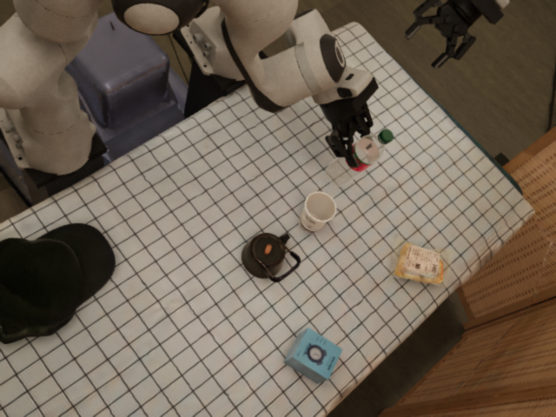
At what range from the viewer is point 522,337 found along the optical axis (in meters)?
1.58

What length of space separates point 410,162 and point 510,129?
4.726 feet

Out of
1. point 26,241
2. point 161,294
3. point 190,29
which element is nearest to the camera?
point 26,241

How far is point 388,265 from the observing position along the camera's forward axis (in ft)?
4.27

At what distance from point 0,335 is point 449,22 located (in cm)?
110.3

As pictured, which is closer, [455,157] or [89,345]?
[89,345]

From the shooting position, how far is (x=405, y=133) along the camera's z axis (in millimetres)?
1485

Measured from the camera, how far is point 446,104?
102.22 inches

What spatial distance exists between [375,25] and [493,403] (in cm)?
196.8

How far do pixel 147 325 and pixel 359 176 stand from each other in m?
0.63

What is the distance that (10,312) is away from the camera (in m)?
1.01

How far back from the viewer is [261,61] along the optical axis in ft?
3.22

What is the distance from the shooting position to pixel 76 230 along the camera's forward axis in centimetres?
113.0

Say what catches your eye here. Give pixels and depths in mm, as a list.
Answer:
- dark green cap (43, 301): 1020 mm
- blue box (321, 350): 1099 mm
- clear food bag (411, 261): 1278 mm
- dark lid (269, 245): 1177 mm
- white cup (314, 209): 1290 mm
- clear plastic bottle (365, 146): 1158 mm

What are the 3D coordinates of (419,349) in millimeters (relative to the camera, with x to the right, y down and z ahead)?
(527, 527, 2036)

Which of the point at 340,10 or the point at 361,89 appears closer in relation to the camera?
the point at 361,89

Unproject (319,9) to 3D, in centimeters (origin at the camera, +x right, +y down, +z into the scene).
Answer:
(20.1, -96.9, 265.1)

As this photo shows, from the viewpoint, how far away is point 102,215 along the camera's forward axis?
1178 mm
